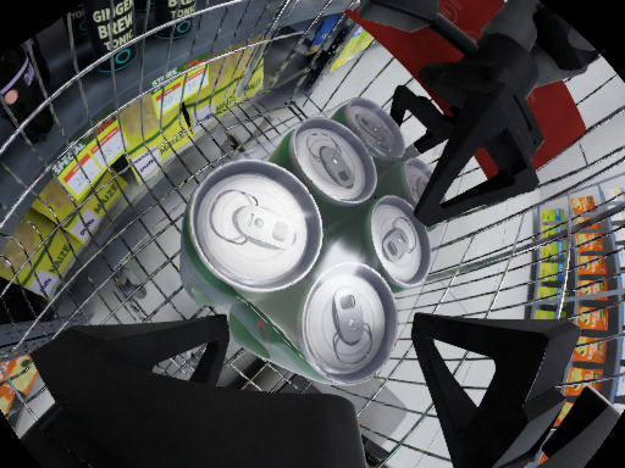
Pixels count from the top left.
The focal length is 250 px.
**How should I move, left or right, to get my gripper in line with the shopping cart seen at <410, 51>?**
My answer: right.

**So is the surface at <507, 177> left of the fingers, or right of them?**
For the surface at <507, 177>, it's right.

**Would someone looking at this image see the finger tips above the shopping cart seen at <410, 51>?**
No.

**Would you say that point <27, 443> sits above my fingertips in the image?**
No.

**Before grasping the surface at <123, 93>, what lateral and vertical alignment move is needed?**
Move 22.4 cm left and 19.3 cm up.

